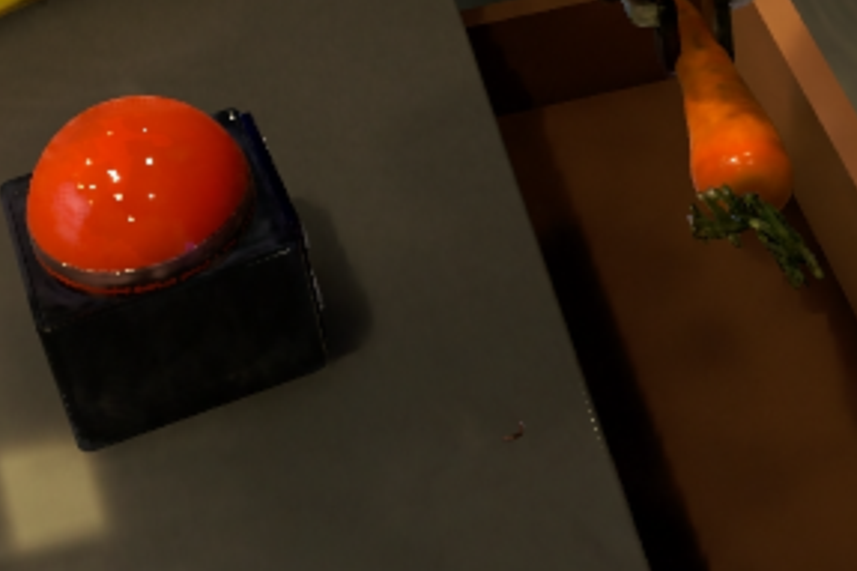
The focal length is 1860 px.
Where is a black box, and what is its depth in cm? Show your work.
Position in the image: (135, 336)
Edges: (106, 101), (215, 405)
Size in pixels = √((215 − 106)² + (405 − 101)²) = 323 px
Actual size ≈ 13.2 cm
Depth = focal length × actual size / size in pixels = 1860 × 13.2 / 323 = 76.0 cm
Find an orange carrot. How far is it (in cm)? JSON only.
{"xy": [733, 165], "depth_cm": 71.6}
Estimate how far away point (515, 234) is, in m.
0.82
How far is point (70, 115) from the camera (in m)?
0.92
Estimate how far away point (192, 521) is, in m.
0.72
